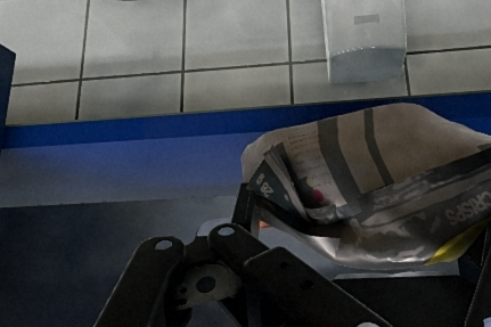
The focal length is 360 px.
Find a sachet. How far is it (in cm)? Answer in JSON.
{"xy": [358, 209], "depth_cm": 13.5}
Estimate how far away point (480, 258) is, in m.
0.127
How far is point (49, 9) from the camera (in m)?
0.735
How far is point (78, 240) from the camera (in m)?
0.596
